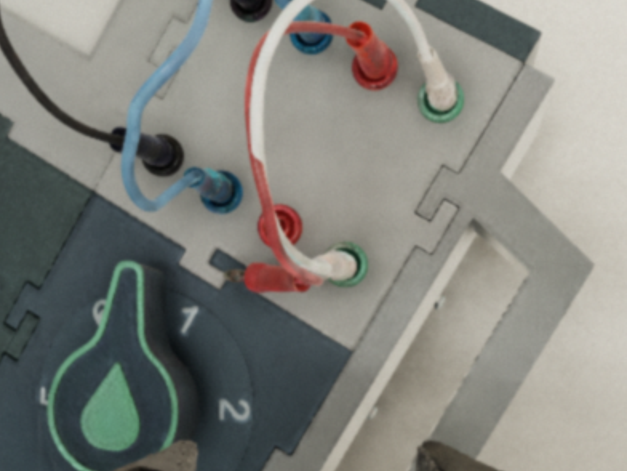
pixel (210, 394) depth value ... 9.6 inches
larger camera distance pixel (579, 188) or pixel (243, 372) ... pixel (579, 188)
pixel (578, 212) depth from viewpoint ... 12.2 inches
